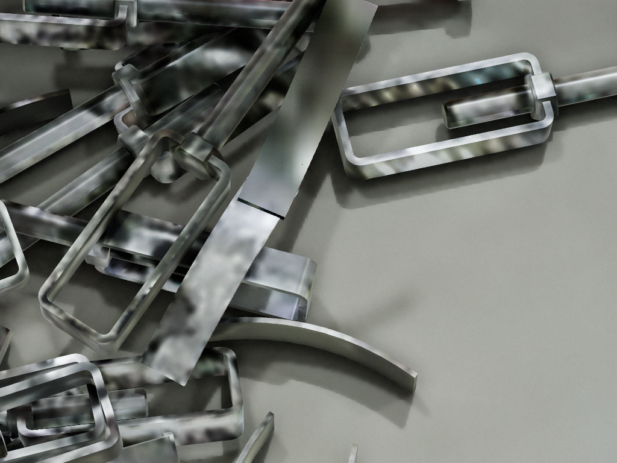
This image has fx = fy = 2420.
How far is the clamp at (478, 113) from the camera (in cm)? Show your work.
Real size ~ 3.2 cm
Edge pixels: (468, 63), (486, 154)
Size in the image = sqrt((486 - 468)**2 + (154 - 63)**2) = 93 px
Distance from the camera = focal length * real size / size in the image = 2420 * 3.2 / 93 = 83.3 cm
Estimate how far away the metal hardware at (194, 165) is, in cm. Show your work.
Real size ~ 3.1 cm
Edge pixels: (152, 135), (229, 191)
Size in the image = sqrt((229 - 152)**2 + (191 - 135)**2) = 95 px
Distance from the camera = focal length * real size / size in the image = 2420 * 3.1 / 95 = 79.0 cm
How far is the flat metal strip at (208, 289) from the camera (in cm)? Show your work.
Real size ~ 6.2 cm
Edge pixels: (160, 373), (255, 208)
Size in the image = sqrt((255 - 160)**2 + (373 - 208)**2) = 190 px
Distance from the camera = focal length * real size / size in the image = 2420 * 6.2 / 190 = 79.0 cm
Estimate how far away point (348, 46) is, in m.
0.810
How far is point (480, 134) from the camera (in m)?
0.823
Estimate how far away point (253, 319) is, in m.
0.795
